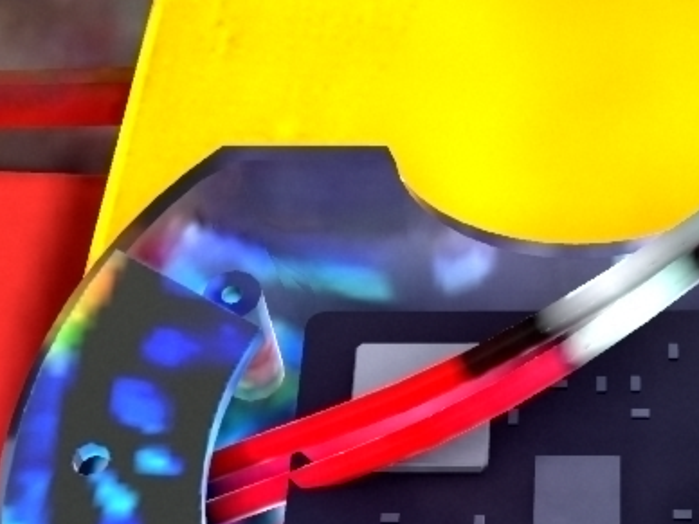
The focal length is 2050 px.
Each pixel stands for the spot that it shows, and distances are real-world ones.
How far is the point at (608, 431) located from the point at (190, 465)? 0.040 m
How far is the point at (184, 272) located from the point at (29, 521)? 0.037 m
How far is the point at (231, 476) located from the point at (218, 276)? 0.023 m
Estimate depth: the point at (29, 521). 0.188 m
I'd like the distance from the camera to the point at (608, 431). 0.195 m
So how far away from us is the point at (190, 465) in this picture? 0.190 m
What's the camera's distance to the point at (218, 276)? 0.213 m
